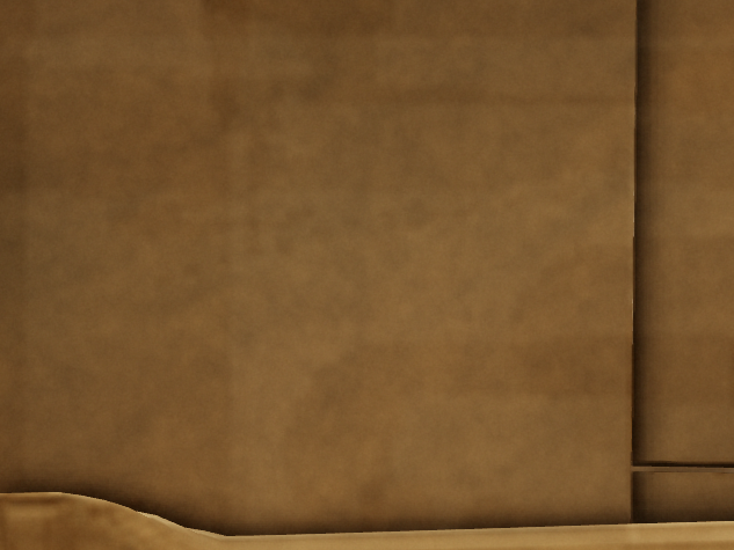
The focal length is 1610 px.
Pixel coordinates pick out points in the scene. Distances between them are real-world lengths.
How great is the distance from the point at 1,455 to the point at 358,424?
0.148 feet

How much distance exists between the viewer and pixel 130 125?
0.197 meters

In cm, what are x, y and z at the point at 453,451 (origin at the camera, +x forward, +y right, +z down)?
(19.5, 1.1, 2.1)

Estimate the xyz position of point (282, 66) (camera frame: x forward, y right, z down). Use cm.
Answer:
(19.4, -1.0, -2.5)

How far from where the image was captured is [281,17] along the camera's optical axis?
19.4 cm

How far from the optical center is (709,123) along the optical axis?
0.196 meters

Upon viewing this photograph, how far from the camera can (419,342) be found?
0.194 metres

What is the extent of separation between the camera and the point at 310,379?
19.6cm

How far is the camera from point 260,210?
0.196 m

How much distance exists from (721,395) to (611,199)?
0.095 ft

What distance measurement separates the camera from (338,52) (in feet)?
0.634

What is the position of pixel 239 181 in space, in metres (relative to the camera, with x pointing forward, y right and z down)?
(0.196, -0.015, -0.011)

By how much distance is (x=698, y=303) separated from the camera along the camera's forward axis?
0.647ft

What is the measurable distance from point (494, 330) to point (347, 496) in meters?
0.027

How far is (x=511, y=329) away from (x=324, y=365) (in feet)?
0.076

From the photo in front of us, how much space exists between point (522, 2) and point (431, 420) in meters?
0.051

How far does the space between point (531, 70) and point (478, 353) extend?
0.113ft

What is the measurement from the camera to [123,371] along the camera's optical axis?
0.199 m
